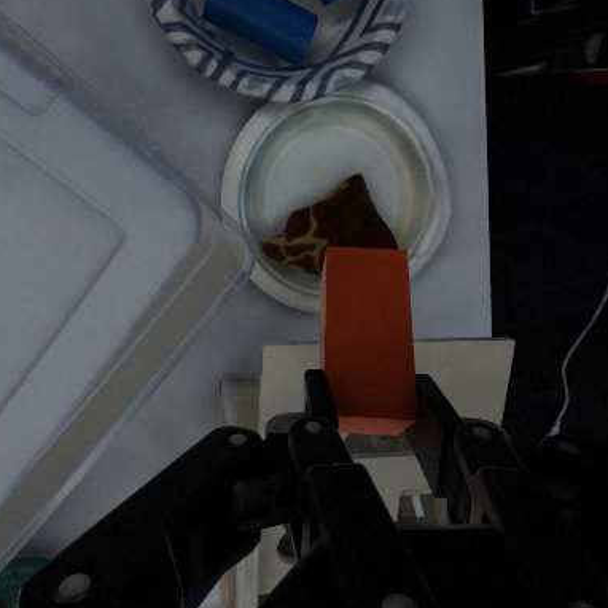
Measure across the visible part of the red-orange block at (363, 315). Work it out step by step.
True size ~ 6.3 cm
Edge pixels: (359, 248), (371, 434)
Size in pixels = sqrt((371 - 359)**2 + (434 - 248)**2) = 186 px
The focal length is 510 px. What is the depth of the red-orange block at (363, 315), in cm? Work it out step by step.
Distance = focal length * true size / size in pixels = 510 * 6.3 / 186 = 17.3 cm
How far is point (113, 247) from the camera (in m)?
0.20
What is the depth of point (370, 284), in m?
0.17
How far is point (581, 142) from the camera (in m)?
1.20
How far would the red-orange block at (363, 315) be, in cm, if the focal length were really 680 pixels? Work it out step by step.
Distance = focal length * true size / size in pixels = 680 * 6.3 / 186 = 23.0 cm
